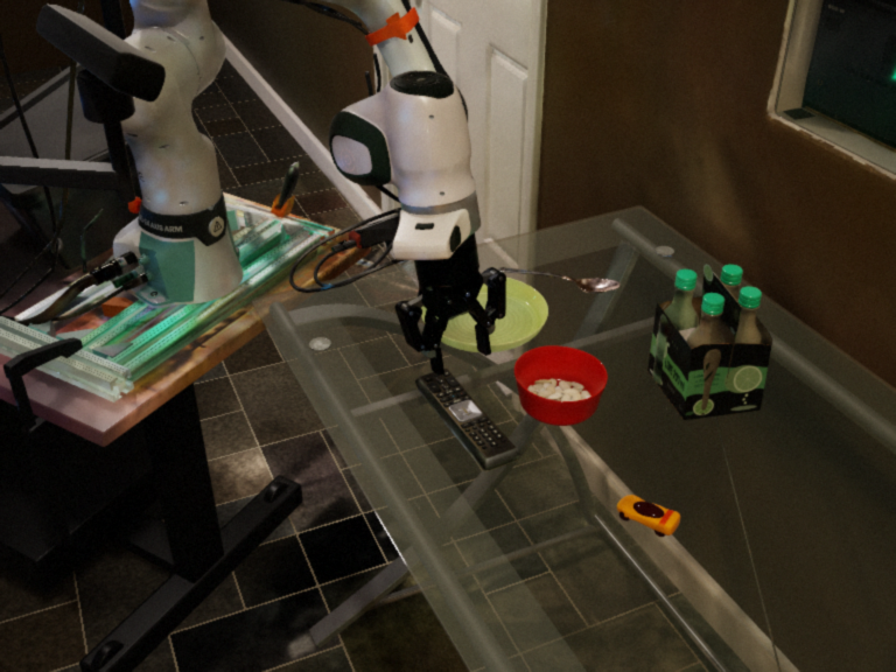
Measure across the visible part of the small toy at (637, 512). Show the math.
Real size ≈ 7.0 cm
Endpoints: (617, 504), (676, 527)
Size in the image = √((676 − 617)² + (527 − 504)²) = 63 px
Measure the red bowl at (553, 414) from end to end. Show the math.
Real size ≈ 11.7 cm
Endpoints: (517, 385), (605, 385)
Size in the image = 605 − 517 = 88 px
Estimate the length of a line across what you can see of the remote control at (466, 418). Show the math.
Real size ≈ 4.7 cm
Endpoints: (451, 432), (480, 408)
Size in the image = √((480 − 451)² + (432 − 408)²) = 38 px
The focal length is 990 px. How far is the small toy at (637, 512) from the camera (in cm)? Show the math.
Depth = focal length × real size ÷ size in the image = 990 × 7.0 ÷ 63 = 110.0 cm
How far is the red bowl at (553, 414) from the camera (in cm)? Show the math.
Depth = focal length × real size ÷ size in the image = 990 × 11.7 ÷ 88 = 131.6 cm
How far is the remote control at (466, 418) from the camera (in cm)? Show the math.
Depth = focal length × real size ÷ size in the image = 990 × 4.7 ÷ 38 = 122.4 cm
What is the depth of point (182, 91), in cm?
129.4
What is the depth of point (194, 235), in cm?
142.6
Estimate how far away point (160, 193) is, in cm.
139.1
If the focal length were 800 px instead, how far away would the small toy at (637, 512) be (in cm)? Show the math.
Depth = focal length × real size ÷ size in the image = 800 × 7.0 ÷ 63 = 88.9 cm
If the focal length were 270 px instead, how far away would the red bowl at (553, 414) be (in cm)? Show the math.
Depth = focal length × real size ÷ size in the image = 270 × 11.7 ÷ 88 = 35.9 cm
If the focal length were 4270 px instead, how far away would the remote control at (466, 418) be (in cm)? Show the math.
Depth = focal length × real size ÷ size in the image = 4270 × 4.7 ÷ 38 = 528.1 cm
